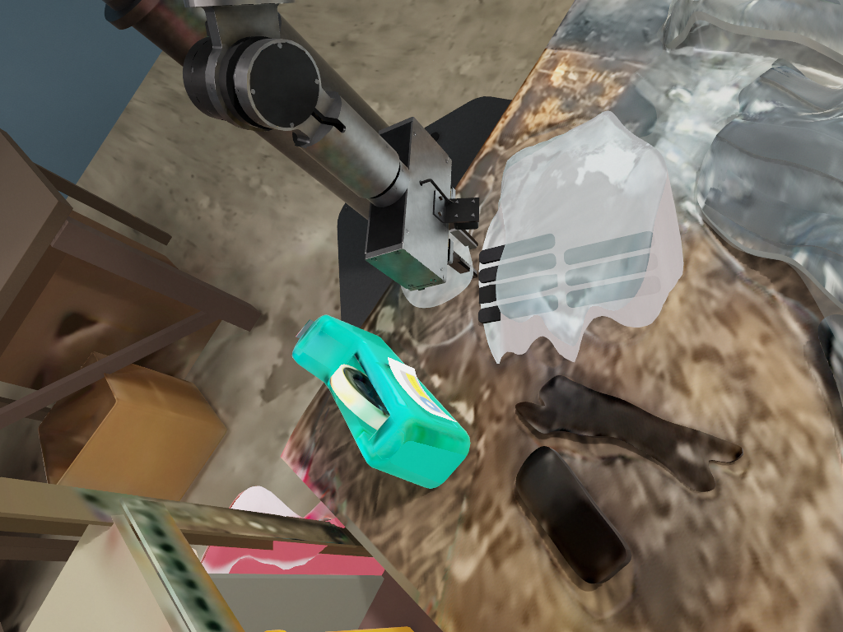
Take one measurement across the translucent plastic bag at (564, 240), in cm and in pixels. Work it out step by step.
Actual size: about 17.1 cm
Opposite edges: (503, 252), (677, 220)
Size in the image = sqrt((677 - 503)^2 + (252 - 220)^2) = 177 px
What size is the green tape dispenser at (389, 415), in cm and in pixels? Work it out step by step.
Actual size: about 21.1 cm
Opposite edges: (312, 321), (444, 481)
Size in the image = sqrt((444 - 312)^2 + (481 - 321)^2) = 207 px
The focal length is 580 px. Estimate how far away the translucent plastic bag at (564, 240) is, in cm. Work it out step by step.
Depth = focal length * actual size / size in the image = 580 * 17.1 / 177 = 56.0 cm
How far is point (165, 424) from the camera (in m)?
1.836
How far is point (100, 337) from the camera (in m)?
1.987
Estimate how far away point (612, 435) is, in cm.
49.8
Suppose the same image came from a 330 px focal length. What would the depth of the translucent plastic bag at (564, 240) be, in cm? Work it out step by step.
Depth = focal length * actual size / size in the image = 330 * 17.1 / 177 = 31.9 cm
